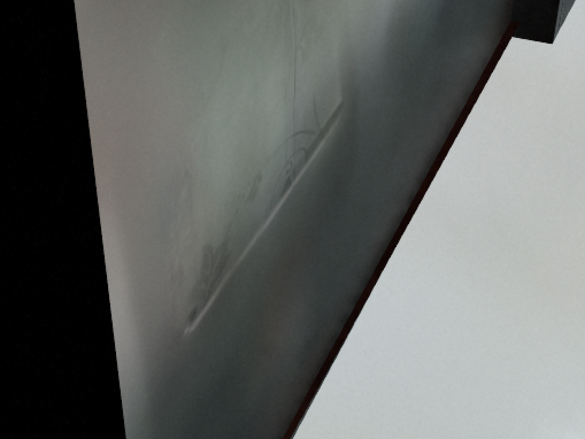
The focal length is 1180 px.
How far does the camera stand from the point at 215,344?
1.247 meters

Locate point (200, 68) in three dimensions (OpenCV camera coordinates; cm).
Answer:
(-8.2, -13.4, 104.8)

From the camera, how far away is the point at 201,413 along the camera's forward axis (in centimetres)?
125.4

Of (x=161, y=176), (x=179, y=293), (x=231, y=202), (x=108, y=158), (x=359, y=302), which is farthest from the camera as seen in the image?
(x=359, y=302)

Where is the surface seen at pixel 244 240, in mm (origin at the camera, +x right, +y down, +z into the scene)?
(-52, 23, 1259)

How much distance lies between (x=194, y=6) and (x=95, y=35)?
0.169 metres

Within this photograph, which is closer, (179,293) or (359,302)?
(179,293)

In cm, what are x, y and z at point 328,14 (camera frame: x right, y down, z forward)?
(4.1, -23.6, 135.7)

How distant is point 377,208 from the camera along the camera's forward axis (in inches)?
70.92

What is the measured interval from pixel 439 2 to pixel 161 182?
3.218 feet

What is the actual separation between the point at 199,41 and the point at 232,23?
72mm

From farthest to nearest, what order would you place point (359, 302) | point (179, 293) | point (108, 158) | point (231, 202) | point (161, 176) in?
point (359, 302) → point (231, 202) → point (179, 293) → point (161, 176) → point (108, 158)

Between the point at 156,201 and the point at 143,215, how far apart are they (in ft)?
0.084

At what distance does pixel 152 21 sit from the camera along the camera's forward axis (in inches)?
36.89

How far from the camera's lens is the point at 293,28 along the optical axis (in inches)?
49.47

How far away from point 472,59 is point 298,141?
0.989 meters

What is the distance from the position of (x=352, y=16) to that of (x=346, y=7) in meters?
0.033

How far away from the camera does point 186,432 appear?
1.224 metres

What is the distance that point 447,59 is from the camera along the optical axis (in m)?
2.041

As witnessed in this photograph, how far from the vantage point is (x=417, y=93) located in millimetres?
1883

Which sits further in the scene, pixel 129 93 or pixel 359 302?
pixel 359 302

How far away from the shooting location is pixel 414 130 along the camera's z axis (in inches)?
75.59

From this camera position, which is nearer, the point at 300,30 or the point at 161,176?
the point at 161,176
